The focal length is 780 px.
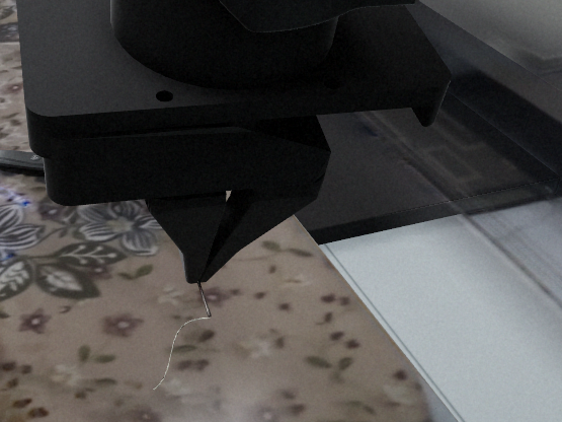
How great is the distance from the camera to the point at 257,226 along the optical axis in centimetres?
22.0

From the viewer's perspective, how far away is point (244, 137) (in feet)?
0.622

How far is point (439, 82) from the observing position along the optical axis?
0.192m

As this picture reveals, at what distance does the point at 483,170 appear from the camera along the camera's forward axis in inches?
65.29

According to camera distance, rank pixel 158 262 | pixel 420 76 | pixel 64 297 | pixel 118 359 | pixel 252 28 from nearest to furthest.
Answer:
1. pixel 252 28
2. pixel 420 76
3. pixel 118 359
4. pixel 64 297
5. pixel 158 262

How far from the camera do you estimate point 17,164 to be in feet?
1.207

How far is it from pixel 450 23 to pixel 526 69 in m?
0.262

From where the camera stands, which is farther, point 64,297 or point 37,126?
point 64,297

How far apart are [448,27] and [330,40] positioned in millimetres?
1782

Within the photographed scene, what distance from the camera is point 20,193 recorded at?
14.05 inches

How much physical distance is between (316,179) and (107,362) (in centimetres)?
12.4

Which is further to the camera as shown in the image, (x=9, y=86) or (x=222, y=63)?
(x=9, y=86)

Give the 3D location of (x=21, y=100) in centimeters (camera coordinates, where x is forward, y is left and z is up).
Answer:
(42.6, 14.6, 6.2)

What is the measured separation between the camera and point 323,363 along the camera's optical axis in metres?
0.292

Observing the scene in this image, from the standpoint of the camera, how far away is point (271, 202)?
0.669ft

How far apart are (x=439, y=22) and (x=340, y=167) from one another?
1.737 feet

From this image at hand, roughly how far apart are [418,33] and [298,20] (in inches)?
2.16

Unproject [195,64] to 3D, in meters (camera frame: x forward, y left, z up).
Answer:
(0.174, 0.019, 0.033)

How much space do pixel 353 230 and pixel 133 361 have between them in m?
1.223

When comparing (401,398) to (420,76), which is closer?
(420,76)

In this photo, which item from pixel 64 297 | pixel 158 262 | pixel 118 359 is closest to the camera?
pixel 118 359

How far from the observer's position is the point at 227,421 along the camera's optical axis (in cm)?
26.5

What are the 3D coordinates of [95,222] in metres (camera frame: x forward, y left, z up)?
(0.345, 0.083, -0.005)
